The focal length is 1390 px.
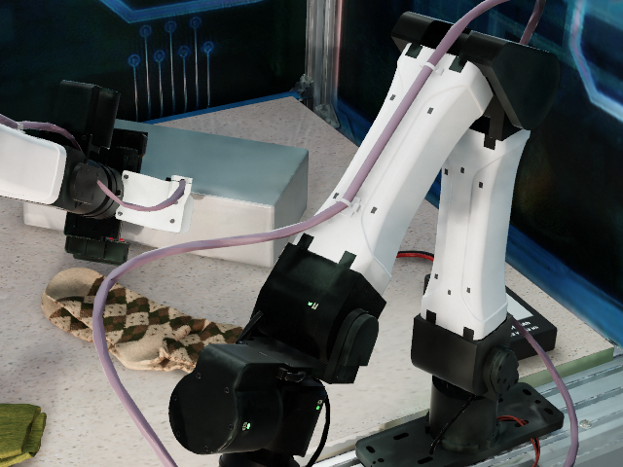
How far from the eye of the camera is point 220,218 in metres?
1.57

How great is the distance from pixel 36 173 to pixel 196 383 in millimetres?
378

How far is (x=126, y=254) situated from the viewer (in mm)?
1494

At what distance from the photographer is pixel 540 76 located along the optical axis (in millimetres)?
1072

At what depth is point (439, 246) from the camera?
46.13 inches

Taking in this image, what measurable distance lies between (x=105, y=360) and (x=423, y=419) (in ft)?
1.55

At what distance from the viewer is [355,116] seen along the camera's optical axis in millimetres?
1990

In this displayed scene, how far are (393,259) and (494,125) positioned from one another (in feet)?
0.48

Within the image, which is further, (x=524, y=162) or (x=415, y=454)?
(x=524, y=162)

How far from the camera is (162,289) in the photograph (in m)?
1.53

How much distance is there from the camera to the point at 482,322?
1181mm

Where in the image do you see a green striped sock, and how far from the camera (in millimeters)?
[35,432], 1298 millimeters

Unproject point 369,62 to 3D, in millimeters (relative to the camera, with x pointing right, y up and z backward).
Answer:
(80, 237, -1923)

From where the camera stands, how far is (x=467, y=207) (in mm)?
1134

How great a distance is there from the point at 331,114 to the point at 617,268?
0.60 meters

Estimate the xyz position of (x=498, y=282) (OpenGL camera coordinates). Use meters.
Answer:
(0.161, -0.042, -1.192)

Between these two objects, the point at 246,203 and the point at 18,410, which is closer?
the point at 18,410

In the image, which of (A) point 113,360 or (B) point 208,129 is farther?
(B) point 208,129
